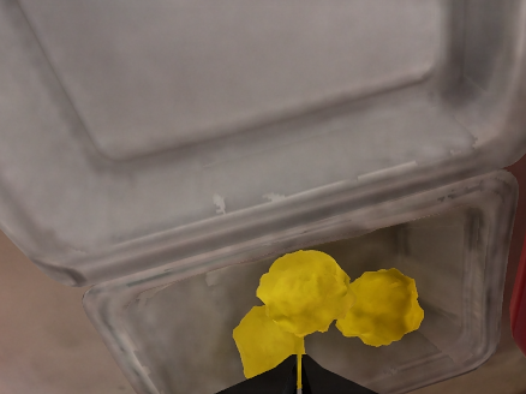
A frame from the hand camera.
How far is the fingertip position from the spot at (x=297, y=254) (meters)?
From the fingertips, the distance to the spot at (x=297, y=254) comes to 0.052 m.
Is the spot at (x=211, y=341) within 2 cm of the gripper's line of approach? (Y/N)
N.
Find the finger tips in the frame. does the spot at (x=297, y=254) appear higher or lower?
In the frame, the spot at (x=297, y=254) appears higher than the finger tips.
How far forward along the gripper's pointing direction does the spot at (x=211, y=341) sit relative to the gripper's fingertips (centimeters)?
Ignoring sideways offset, the spot at (x=211, y=341) is ahead of the fingertips along the gripper's pointing direction by 1.4 cm.
